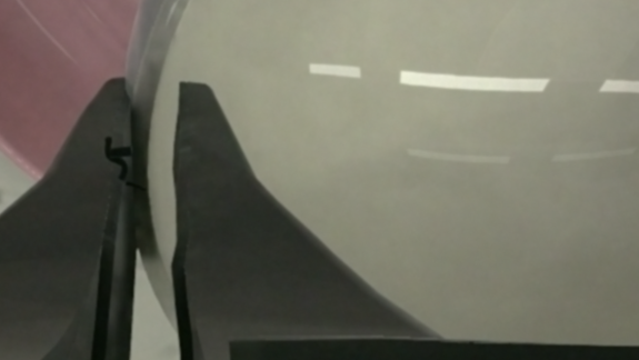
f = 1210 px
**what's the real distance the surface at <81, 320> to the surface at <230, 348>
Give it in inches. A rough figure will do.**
2 inches

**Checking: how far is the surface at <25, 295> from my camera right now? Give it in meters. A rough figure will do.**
0.08 meters

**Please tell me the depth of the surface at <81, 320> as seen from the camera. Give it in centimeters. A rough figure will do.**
8 centimeters

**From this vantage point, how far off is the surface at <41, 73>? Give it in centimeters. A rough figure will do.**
23 centimeters

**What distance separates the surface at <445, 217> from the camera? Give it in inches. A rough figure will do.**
8 inches

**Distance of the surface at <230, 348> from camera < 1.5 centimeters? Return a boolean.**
False

